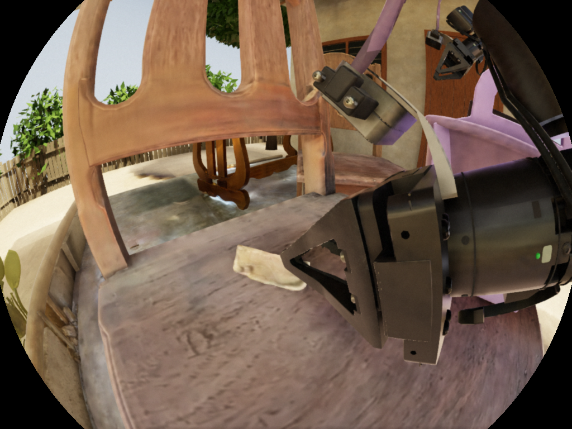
[request] Which one is more distant from the lens: the point at x=277, y=233 or the point at x=298, y=86?
[reply] Between the point at x=277, y=233 and the point at x=298, y=86, the one lying at greater depth is the point at x=298, y=86.
[request] Who is nearer to the camera, the point at x=292, y=286 or the point at x=291, y=270?
[reply] Of the two, the point at x=292, y=286 and the point at x=291, y=270, the one nearest the camera is the point at x=291, y=270.
[request] Depth to the point at x=298, y=373, please. Round it.
[reply] Measured from the camera, the point at x=298, y=373 is 10 cm away.
[request] At what distance from the camera does the point at x=268, y=370 appear? Round it.
[reply] In this image, the depth of the point at x=268, y=370 is roughly 10 cm.
[request] In this picture, how far from the camera is the point at x=249, y=370? Round it.
[reply] The point at x=249, y=370 lies at roughly 10 cm from the camera.
